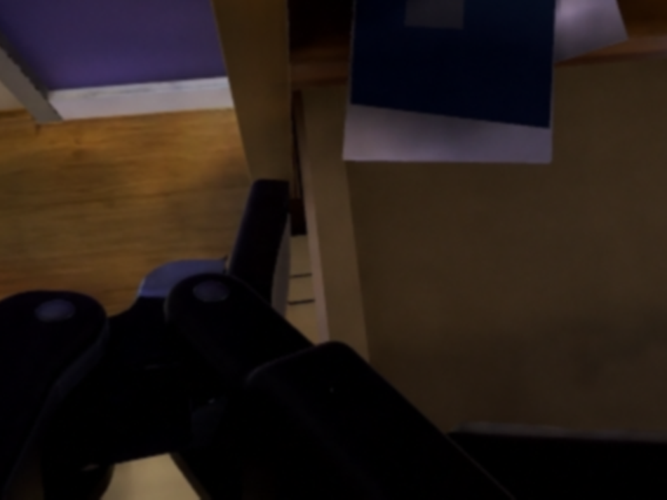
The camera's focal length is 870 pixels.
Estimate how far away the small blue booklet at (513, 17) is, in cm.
23.4
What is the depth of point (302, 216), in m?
0.348
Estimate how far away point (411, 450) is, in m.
0.084
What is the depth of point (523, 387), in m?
0.327
